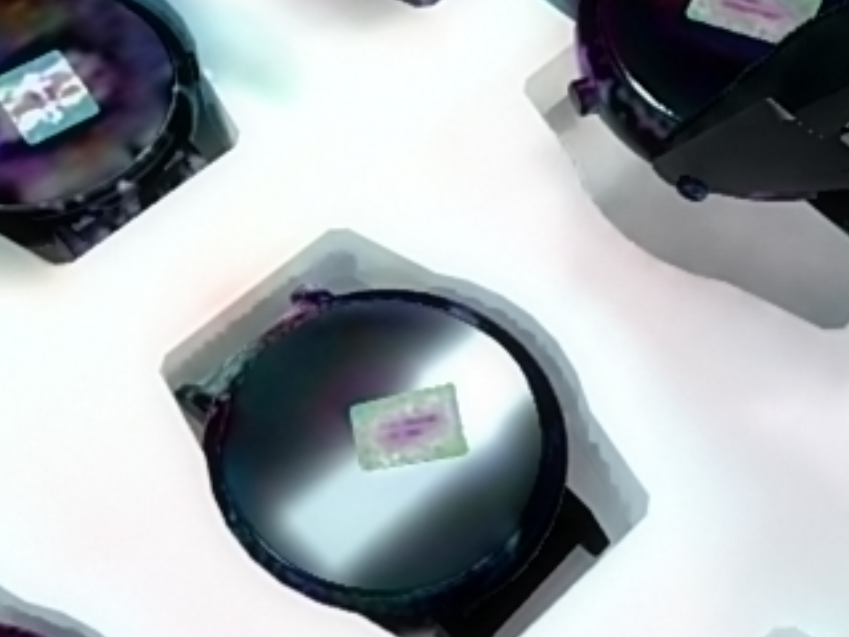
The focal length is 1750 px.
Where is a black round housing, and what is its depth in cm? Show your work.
Location: (322, 463)
Endpoints: (265, 329), (530, 594)
Span in pixels = sqrt((530 - 265)**2 + (594 - 329)**2) = 375 px
Actual span ~ 4.7 cm
Distance = focal length * actual span / span in pixels = 1750 * 4.7 / 375 = 21.9 cm
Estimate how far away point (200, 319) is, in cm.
22.8
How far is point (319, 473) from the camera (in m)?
0.216
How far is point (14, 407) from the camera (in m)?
0.220
